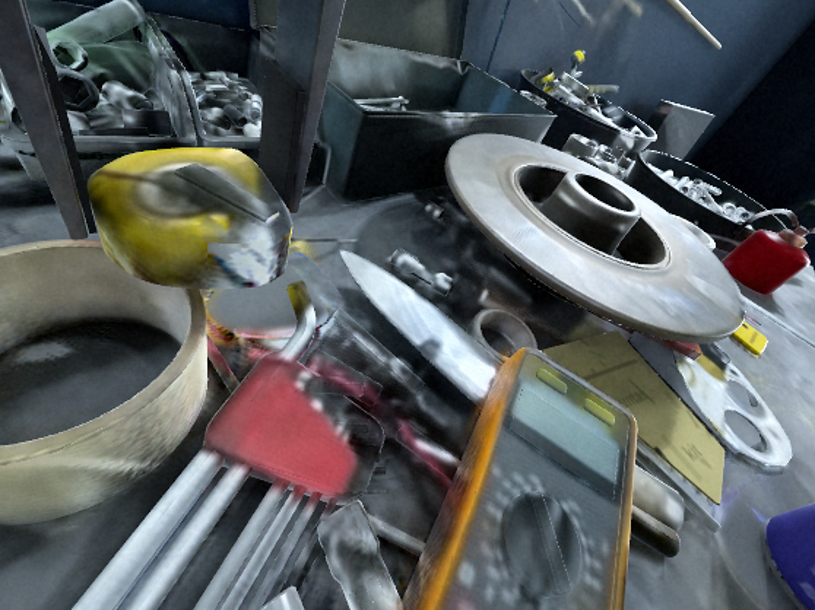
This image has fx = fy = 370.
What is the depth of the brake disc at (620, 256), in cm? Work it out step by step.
Physical span: about 24.0 cm
Edge pixels: (445, 161), (743, 323)
Apparent span = sqrt((743 - 445)^2 + (323 - 161)^2) = 339 px
Depth = focal length * physical span / apparent span = 370 * 24.0 / 339 = 26.2 cm
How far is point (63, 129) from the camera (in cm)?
9.7
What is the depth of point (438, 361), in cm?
21.5
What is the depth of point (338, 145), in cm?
30.2
